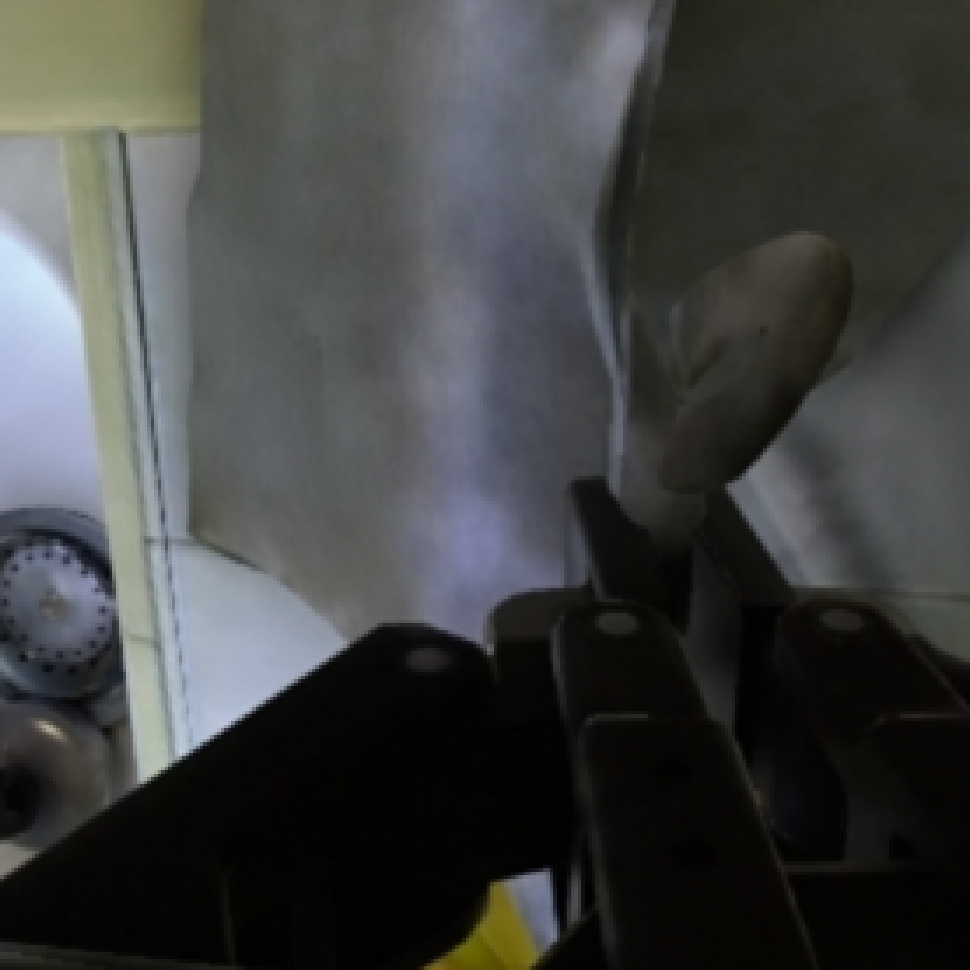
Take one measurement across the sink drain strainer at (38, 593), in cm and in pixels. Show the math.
Actual size ≈ 7.7 cm
Edges: (38, 536), (38, 696)
Size in pixels = 696 − 536 = 160 px
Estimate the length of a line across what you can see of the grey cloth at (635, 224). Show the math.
Actual size ≈ 15.5 cm
Edges: (199, 150), (923, 273)
Size in pixels = √((923 − 199)² + (273 − 150)²) = 734 px
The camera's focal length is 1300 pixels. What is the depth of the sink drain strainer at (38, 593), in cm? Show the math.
Depth = focal length × actual size / size in pixels = 1300 × 7.7 / 160 = 62.6 cm
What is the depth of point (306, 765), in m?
0.100
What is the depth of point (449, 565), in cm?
20.9
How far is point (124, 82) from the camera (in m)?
0.309
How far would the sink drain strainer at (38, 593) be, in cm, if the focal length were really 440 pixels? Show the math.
Depth = focal length × actual size / size in pixels = 440 × 7.7 / 160 = 21.2 cm
